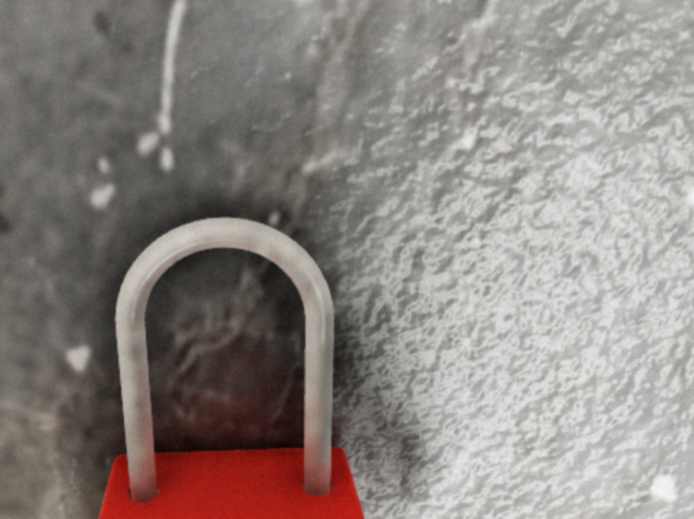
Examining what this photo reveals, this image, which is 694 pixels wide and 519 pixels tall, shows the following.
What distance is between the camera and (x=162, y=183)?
0.090 metres

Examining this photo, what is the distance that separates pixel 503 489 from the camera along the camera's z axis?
118 millimetres

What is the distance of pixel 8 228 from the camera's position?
8.8 centimetres

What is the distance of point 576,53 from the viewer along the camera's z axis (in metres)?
0.096

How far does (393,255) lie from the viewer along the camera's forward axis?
100 mm

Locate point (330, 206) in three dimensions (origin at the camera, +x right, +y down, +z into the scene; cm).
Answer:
(-0.3, -0.8, 9.6)

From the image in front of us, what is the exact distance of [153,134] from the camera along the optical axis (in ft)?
0.287

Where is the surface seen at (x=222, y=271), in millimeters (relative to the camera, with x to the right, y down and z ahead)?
(-20, 2, 96)

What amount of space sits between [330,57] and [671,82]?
0.162 feet

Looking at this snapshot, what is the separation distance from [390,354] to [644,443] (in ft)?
0.159

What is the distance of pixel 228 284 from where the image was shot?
0.317 ft

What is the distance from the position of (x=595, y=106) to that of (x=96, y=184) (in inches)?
2.89

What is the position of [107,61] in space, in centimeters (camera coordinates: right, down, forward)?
(-3.4, -2.7, 8.3)

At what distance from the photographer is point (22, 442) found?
0.324 feet

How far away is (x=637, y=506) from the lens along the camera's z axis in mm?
124
